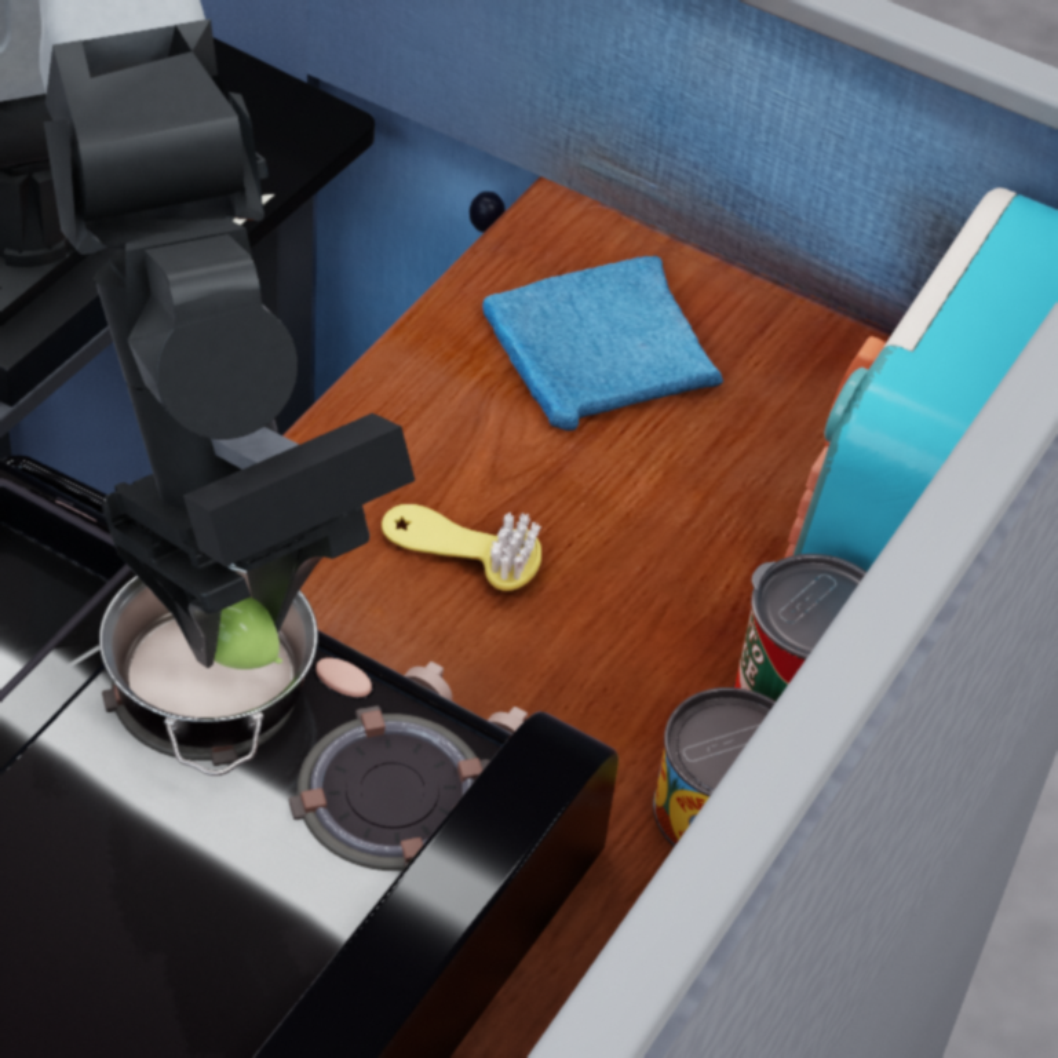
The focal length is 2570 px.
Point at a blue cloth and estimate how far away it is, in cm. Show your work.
Position in the image: (642, 334)
Endpoints: (515, 367), (684, 315)
Apparent size = sqrt((684 - 515)^2 + (367 - 315)^2) = 177 px
Actual size: about 10.7 cm
Distance from the camera = focal length * actual size / apparent size = 2570 * 10.7 / 177 = 155.4 cm
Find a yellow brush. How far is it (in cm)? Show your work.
Position in the image: (510, 551)
Endpoints: (392, 542), (541, 553)
Apparent size = sqrt((541 - 392)^2 + (553 - 542)^2) = 149 px
Actual size: about 7.9 cm
Distance from the camera = focal length * actual size / apparent size = 2570 * 7.9 / 149 = 136.3 cm
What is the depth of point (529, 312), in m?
1.486
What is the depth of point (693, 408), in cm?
145.7
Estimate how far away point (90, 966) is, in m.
1.123
